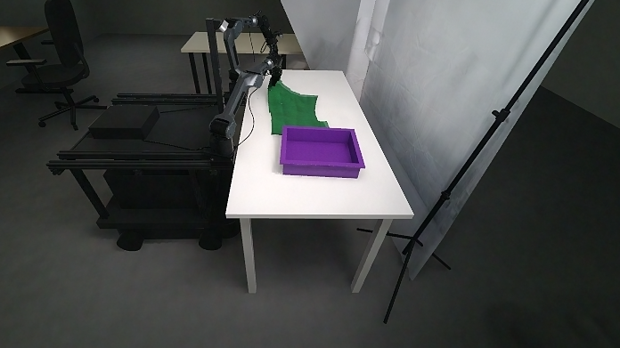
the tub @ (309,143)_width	0.35 m
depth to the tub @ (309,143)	1.30 m
